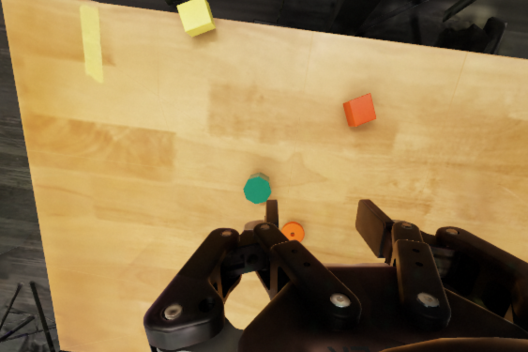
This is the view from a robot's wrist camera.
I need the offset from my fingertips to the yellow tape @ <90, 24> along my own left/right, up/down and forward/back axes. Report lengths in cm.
left 26.5 cm, then up 16.0 cm, then forward 23.8 cm
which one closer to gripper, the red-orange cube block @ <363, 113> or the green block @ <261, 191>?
the green block
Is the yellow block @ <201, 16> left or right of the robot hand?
left
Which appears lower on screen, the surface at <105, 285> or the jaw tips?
the surface at <105, 285>
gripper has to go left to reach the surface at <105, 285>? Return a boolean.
true
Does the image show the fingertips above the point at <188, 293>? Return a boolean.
true
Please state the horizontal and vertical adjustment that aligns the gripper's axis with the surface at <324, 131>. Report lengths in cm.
right 5.0 cm, then up 2.7 cm
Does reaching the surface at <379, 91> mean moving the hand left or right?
right
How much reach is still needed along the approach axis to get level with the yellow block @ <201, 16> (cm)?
approximately 20.2 cm
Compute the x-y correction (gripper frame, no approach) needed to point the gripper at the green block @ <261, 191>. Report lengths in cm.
left 4.2 cm, then down 4.7 cm
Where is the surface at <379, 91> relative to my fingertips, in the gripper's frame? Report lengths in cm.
right 12.0 cm, then up 8.0 cm, then forward 21.4 cm
